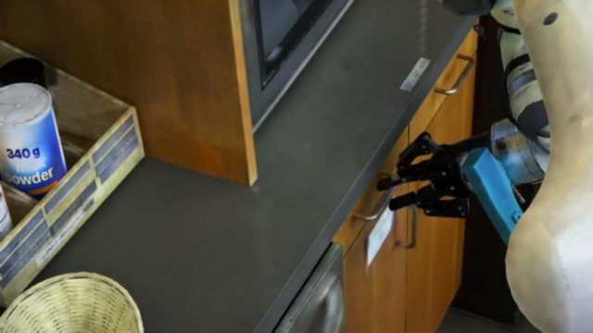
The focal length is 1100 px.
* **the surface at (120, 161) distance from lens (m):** 1.42
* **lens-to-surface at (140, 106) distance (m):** 1.41
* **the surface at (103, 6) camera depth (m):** 1.33
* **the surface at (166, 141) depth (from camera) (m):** 1.43
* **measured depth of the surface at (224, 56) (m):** 1.28
